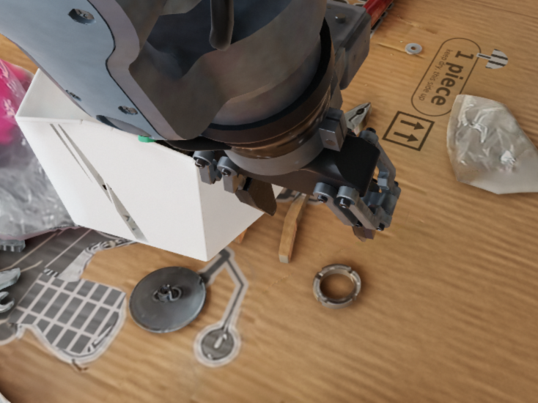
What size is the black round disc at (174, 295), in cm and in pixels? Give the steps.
Actual span ≈ 6.0 cm
Endpoints: (132, 317), (203, 281)
Span in the image = √((203 − 132)² + (317 − 281)²) = 80 px
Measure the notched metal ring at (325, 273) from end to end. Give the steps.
Actual span ≈ 3.9 cm
Endpoints: (312, 286), (360, 286)
Span in the image = 360 − 312 = 48 px
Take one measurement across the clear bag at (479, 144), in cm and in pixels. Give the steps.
Actual span ≈ 8.3 cm
Endpoints: (447, 144), (533, 144)
Span in the image = 533 − 447 = 86 px
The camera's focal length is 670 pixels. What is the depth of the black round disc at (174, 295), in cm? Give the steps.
Depth = focal length × actual span / span in the image = 670 × 6.0 / 80 = 50.2 cm
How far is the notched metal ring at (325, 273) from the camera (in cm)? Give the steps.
Depth = focal length × actual span / span in the image = 670 × 3.9 / 48 = 54.4 cm
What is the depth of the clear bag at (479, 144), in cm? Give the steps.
Depth = focal length × actual span / span in the image = 670 × 8.3 / 86 = 64.7 cm
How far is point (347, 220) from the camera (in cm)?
34.7
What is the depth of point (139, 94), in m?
0.170
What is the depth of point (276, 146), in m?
0.271
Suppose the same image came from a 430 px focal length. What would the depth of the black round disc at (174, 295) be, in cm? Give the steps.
Depth = focal length × actual span / span in the image = 430 × 6.0 / 80 = 32.2 cm
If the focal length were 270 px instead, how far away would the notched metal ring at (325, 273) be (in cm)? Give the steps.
Depth = focal length × actual span / span in the image = 270 × 3.9 / 48 = 21.9 cm
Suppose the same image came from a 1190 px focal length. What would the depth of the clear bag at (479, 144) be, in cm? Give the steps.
Depth = focal length × actual span / span in the image = 1190 × 8.3 / 86 = 114.8 cm
